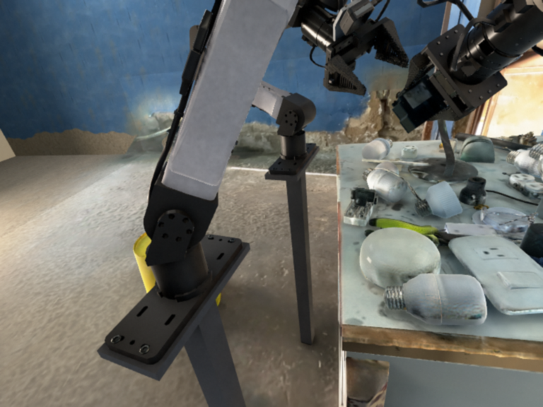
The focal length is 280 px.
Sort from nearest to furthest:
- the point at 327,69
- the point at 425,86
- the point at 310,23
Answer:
the point at 425,86 < the point at 327,69 < the point at 310,23

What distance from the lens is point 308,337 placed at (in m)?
1.044

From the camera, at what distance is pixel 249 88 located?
0.821 feet

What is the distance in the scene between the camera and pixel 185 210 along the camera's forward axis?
281mm

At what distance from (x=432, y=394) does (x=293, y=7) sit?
0.395 m

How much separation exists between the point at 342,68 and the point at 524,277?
1.252 feet

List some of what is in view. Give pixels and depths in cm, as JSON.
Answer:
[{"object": "grey domed block", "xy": [480, 148], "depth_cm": 60.4}, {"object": "white double outlet", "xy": [522, 185], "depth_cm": 48.3}, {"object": "white bulb", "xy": [376, 149], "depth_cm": 64.3}]

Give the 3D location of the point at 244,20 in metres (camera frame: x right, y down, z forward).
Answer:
(-0.021, -0.144, 0.224)

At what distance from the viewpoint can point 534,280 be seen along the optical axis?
0.289 meters

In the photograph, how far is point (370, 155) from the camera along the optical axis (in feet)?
2.157

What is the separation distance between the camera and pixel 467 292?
0.861 ft

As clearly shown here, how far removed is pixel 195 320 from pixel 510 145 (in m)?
0.737

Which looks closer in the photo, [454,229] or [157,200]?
[157,200]

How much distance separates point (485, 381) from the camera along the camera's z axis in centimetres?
27.5

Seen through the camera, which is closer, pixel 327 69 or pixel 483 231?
pixel 483 231

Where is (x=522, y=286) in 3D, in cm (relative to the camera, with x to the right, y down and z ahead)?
(24.9, 8.2, 28.3)

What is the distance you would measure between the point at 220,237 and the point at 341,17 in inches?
15.71

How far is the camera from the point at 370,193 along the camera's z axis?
0.466 m
